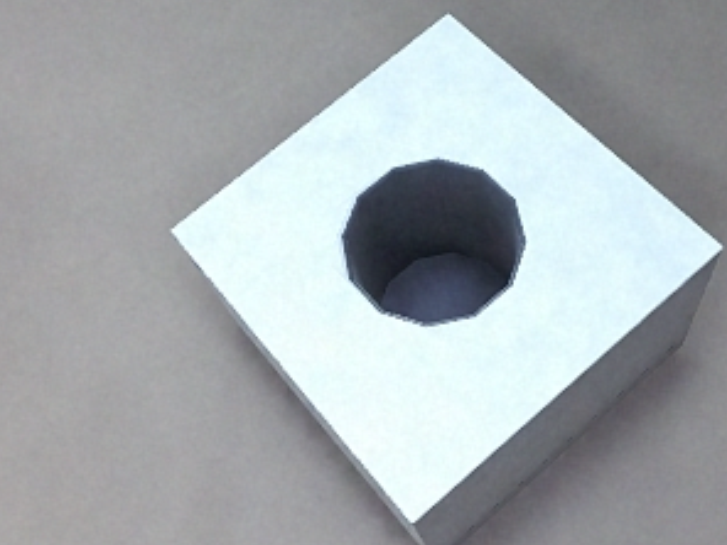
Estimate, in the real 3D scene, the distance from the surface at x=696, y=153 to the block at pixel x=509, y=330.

~7.1 centimetres

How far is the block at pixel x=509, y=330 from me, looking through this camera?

The block at pixel x=509, y=330 sits about 13.5 centimetres away.

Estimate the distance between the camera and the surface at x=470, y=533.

16.3 centimetres.

